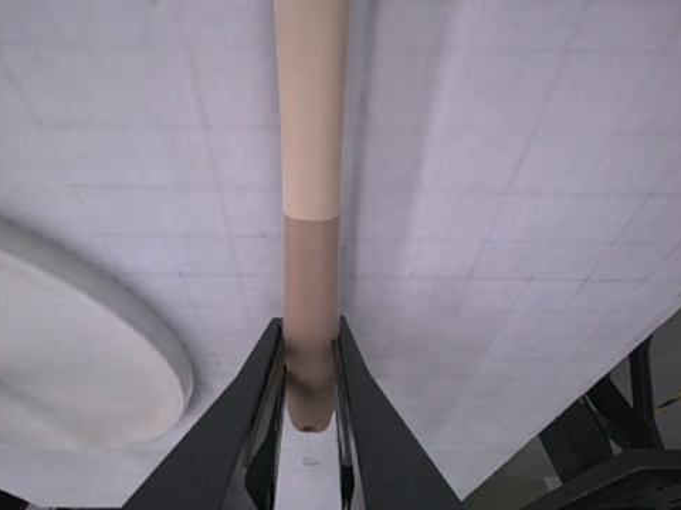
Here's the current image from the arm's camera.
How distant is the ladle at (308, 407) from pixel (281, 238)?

Roughly 0.072 meters

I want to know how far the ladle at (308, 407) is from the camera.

Roughly 0.126 meters

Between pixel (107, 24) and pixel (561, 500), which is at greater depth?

Pixel (561, 500)

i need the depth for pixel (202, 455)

Roughly 0.062 meters

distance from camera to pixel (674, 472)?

Roughly 0.247 meters

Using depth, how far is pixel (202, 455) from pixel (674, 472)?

Roughly 0.363 meters

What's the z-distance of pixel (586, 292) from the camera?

Roughly 0.136 meters

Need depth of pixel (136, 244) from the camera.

Roughly 0.111 meters

